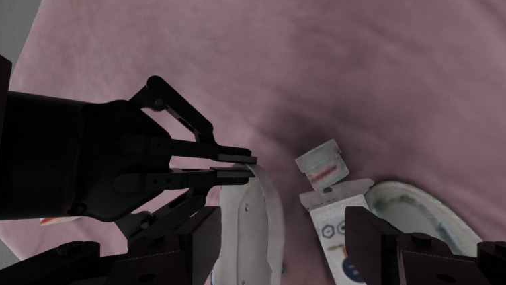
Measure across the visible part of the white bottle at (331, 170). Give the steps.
True size ≈ 4.7 cm
Edge pixels: (310, 182), (345, 164)
Apparent size = √((345 − 310)² + (182 − 164)²) = 39 px
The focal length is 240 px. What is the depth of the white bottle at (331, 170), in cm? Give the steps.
Depth = focal length × true size / apparent size = 240 × 4.7 / 39 = 28.9 cm
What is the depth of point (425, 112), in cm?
29.9
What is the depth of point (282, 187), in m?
0.34
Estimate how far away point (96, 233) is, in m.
0.44
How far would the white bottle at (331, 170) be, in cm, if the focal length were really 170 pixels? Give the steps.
Depth = focal length × true size / apparent size = 170 × 4.7 / 39 = 20.5 cm
